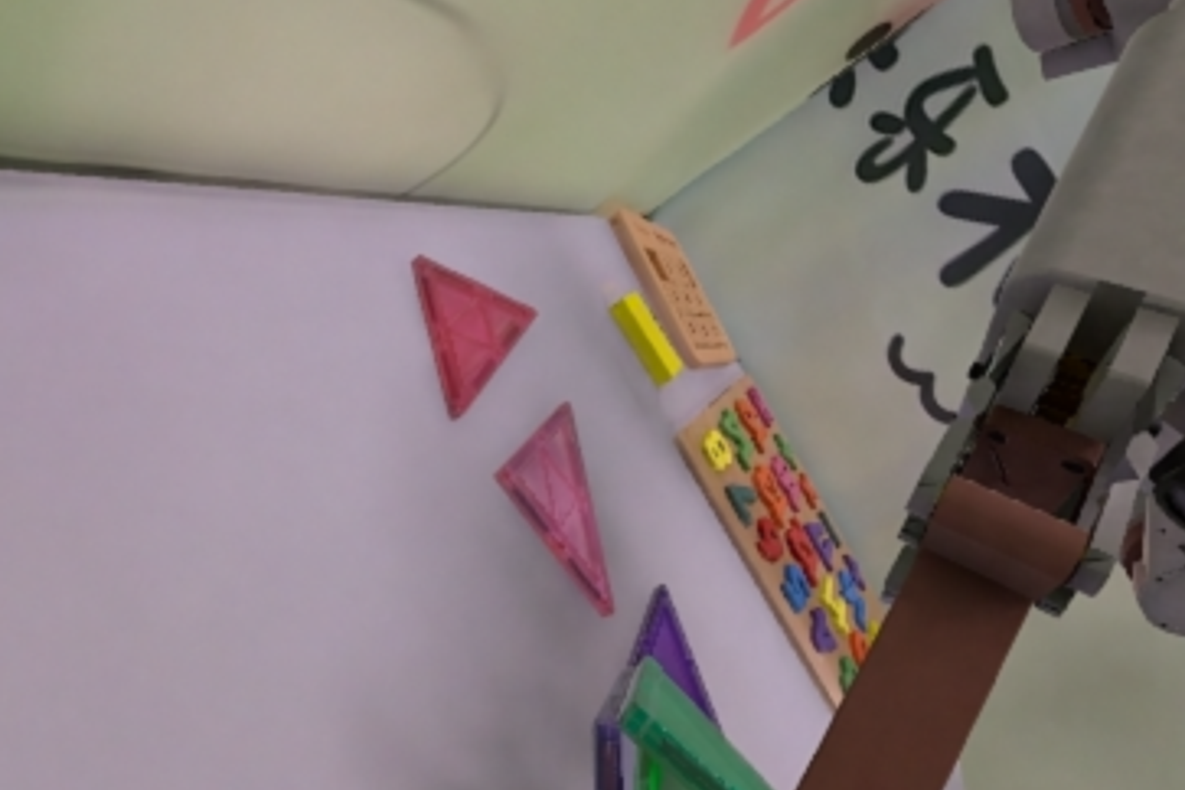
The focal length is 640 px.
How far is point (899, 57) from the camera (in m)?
0.52
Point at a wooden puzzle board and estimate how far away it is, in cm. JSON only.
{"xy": [821, 670], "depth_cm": 40.8}
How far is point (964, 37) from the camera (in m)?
0.50
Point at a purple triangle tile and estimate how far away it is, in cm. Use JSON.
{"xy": [618, 775], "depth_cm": 13.4}
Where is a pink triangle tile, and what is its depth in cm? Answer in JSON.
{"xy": [556, 504], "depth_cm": 25.2}
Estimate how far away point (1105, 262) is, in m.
0.13
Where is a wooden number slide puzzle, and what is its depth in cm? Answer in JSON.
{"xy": [638, 246], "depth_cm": 47.7}
